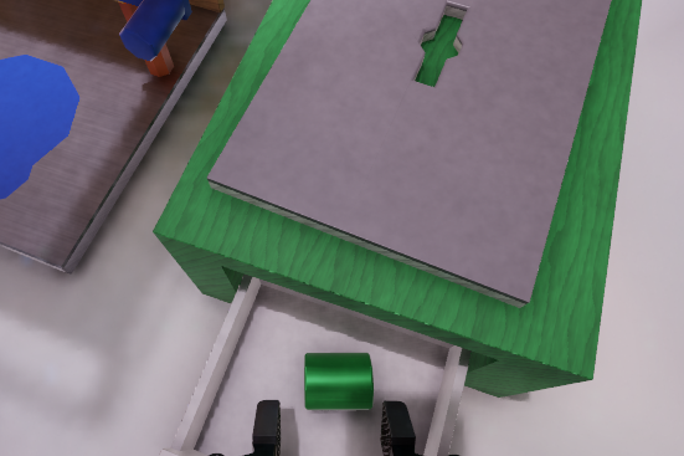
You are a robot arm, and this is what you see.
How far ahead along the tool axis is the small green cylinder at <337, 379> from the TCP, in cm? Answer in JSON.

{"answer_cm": 1.8}

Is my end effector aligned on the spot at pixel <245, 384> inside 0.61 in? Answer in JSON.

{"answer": false}

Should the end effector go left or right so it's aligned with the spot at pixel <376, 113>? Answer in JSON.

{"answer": "right"}

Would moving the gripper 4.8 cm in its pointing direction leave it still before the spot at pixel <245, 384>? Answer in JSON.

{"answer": false}

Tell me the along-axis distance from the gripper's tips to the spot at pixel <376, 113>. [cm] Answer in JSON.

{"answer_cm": 3.9}

